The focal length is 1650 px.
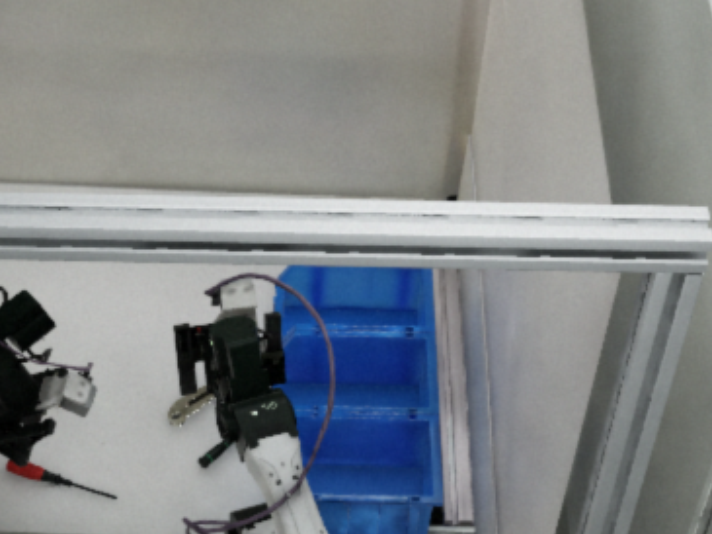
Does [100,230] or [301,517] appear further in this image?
[301,517]

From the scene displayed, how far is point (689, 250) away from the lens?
4.356 feet

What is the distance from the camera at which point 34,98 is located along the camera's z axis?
263.7 centimetres

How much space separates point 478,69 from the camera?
259.1cm

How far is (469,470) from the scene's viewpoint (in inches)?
95.25

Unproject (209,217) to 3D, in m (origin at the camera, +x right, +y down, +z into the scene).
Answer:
(-0.118, -0.040, 1.330)

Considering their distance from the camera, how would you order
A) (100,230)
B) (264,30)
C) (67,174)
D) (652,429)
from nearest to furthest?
1. (100,230)
2. (652,429)
3. (264,30)
4. (67,174)

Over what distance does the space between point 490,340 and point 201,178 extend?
66.8 centimetres

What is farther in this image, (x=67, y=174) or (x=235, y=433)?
(x=67, y=174)

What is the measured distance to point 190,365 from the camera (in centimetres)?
214.0

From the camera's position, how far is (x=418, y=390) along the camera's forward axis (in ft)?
8.201

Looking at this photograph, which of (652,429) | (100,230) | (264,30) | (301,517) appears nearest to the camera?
(100,230)

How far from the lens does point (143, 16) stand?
2.519 meters

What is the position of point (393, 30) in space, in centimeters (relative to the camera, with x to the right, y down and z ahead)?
(5.6, -36.2, 253.6)

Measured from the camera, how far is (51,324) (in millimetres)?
2205

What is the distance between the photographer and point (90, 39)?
8.373ft

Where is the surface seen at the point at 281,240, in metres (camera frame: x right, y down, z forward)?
(-0.059, -0.021, 1.314)

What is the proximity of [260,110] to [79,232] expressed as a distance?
136.7cm

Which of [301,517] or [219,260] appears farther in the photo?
[301,517]

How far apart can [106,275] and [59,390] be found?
0.457 metres

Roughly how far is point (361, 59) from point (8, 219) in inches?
52.57

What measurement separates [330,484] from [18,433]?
457mm

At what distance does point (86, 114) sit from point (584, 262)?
148.1cm
